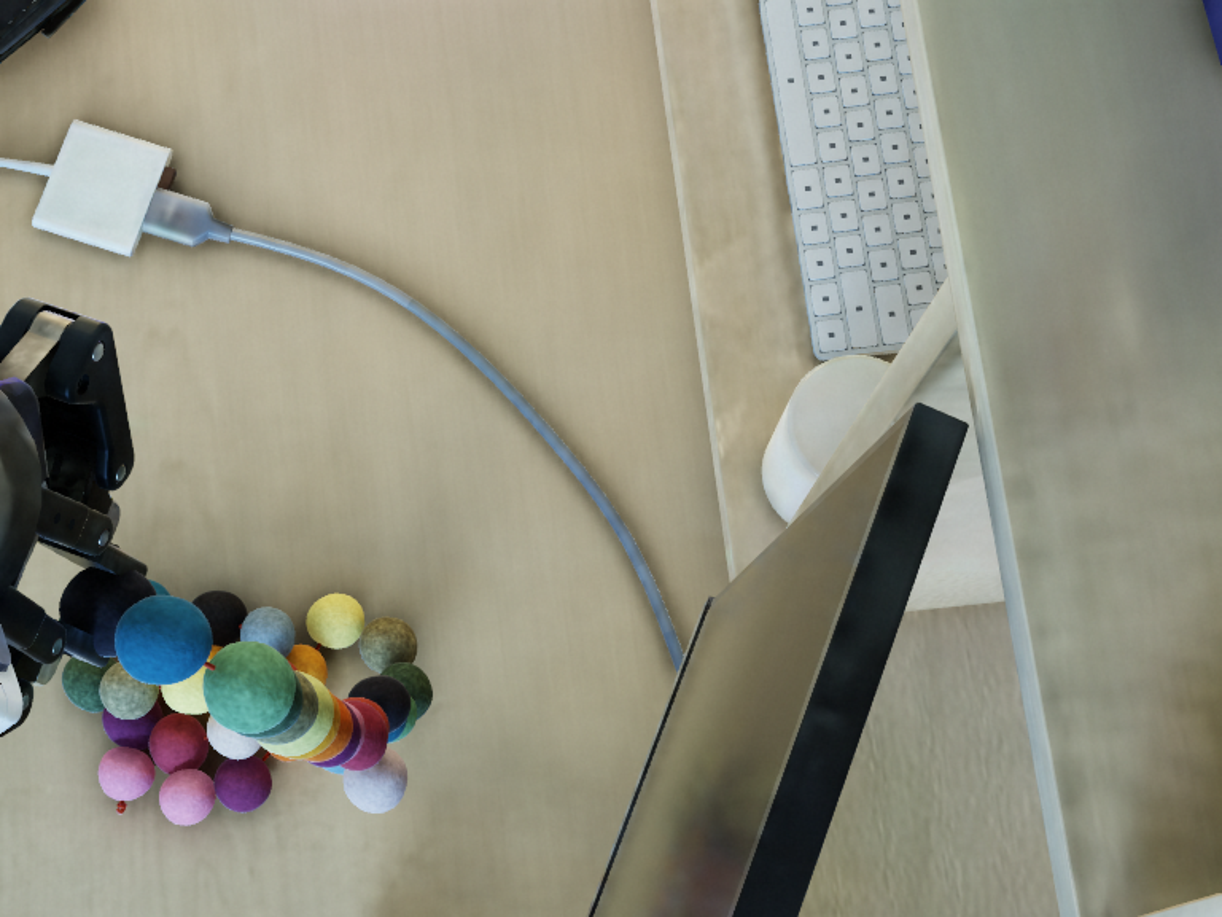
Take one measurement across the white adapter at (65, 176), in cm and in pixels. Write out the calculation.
Actual size ≈ 7.5 cm
Opposite edges: (10, 159), (150, 203)
Size in the image = sqrt((150 - 10)^2 + (203 - 159)^2) = 147 px
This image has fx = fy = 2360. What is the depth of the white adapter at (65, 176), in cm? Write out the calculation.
Distance from the camera = focal length * actual size / size in the image = 2360 * 7.5 / 147 = 120.4 cm
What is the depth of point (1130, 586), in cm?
66.0
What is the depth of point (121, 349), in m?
1.164
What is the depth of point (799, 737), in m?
0.649
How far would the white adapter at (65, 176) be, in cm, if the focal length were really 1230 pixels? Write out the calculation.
Distance from the camera = focal length * actual size / size in the image = 1230 * 7.5 / 147 = 62.8 cm
